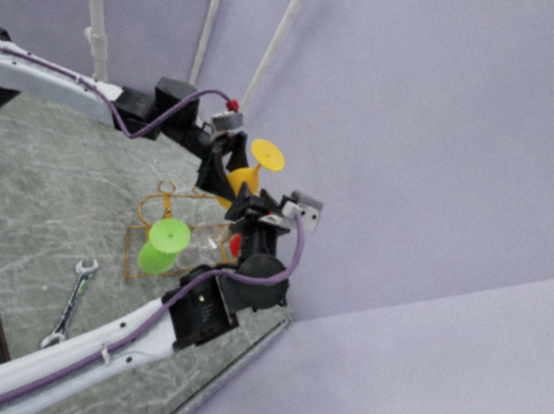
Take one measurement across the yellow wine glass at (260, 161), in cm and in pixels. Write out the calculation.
Physical size ≈ 12.7 cm
Endpoints: (233, 189), (276, 146)
Apparent size = √((276 − 233)² + (189 − 146)²) = 61 px
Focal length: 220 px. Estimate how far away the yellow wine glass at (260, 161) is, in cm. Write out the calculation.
Distance = focal length × physical size / apparent size = 220 × 12.7 / 61 = 45.8 cm
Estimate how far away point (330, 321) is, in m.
0.74
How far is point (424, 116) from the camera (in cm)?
47.0
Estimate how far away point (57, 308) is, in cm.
53.5
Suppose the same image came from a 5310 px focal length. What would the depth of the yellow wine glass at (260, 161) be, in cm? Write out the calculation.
Distance = focal length × physical size / apparent size = 5310 × 12.7 / 61 = 1105.5 cm
